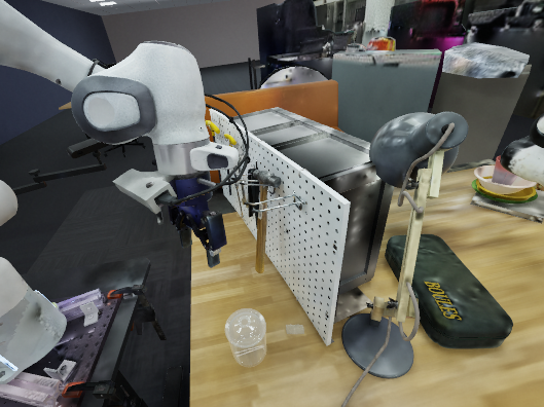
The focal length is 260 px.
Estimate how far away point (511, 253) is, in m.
0.803
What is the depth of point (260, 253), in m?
0.736
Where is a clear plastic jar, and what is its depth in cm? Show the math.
Pixel: (243, 356)
Endpoints: (233, 356), (266, 349)
Apparent span = √((266 − 233)² + (356 − 349)²) = 34 px
True span ≈ 7.5 cm
Distance from the camera = focal length × true span ÷ apparent span = 260 × 7.5 ÷ 34 = 57.4 cm
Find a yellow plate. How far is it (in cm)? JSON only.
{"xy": [532, 192], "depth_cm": 95.0}
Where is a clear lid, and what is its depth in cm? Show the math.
Pixel: (245, 330)
Endpoints: (225, 328), (266, 328)
Apparent span = 266 − 225 = 41 px
True span ≈ 9.1 cm
Distance from the camera = focal length × true span ÷ apparent span = 260 × 9.1 ÷ 41 = 57.7 cm
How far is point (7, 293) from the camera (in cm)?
50.9
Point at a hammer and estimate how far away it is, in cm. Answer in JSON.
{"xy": [259, 262], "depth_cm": 75.1}
